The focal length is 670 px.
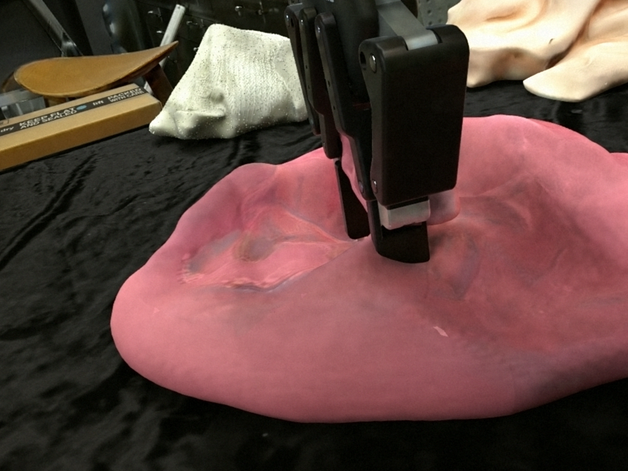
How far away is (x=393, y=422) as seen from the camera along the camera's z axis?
247mm

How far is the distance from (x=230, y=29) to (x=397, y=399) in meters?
0.444

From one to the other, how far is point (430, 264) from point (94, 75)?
4.890ft

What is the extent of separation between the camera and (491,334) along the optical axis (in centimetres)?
23.8

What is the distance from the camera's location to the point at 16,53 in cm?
170.2

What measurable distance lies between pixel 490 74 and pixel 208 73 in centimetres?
24.3

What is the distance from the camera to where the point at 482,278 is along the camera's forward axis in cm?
26.4

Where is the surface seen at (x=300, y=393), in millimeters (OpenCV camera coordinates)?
(-5, 58, 246)

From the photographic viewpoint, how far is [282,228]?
1.044 feet

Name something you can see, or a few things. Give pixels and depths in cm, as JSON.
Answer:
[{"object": "white cloth", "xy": [267, 88], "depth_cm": 56.8}]

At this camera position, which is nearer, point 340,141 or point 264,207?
point 340,141

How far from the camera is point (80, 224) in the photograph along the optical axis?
1.507ft

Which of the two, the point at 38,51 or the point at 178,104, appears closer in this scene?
the point at 178,104

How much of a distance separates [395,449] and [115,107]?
3.140 ft

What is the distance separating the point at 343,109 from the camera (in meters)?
0.235

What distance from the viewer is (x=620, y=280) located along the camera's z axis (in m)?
0.267

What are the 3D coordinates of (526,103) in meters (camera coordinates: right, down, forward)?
(0.168, -0.105, 0.528)

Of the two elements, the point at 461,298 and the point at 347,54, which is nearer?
the point at 347,54
